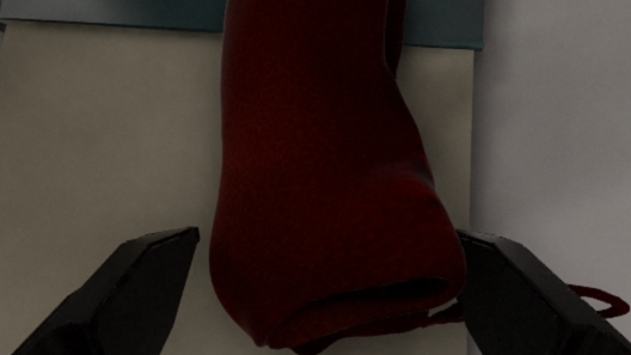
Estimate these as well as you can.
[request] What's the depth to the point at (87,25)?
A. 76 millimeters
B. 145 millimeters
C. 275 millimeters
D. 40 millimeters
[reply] B.
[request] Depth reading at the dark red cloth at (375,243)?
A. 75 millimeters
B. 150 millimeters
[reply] A.
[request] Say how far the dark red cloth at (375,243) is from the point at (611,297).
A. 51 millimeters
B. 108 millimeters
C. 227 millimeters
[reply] A.
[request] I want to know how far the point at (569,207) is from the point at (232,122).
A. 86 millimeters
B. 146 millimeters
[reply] B.
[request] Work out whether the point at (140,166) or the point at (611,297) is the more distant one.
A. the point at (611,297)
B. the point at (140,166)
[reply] B.
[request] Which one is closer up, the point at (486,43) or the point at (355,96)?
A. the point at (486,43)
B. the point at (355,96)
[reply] B.
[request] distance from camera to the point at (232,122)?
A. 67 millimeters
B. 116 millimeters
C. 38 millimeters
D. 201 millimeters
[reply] B.
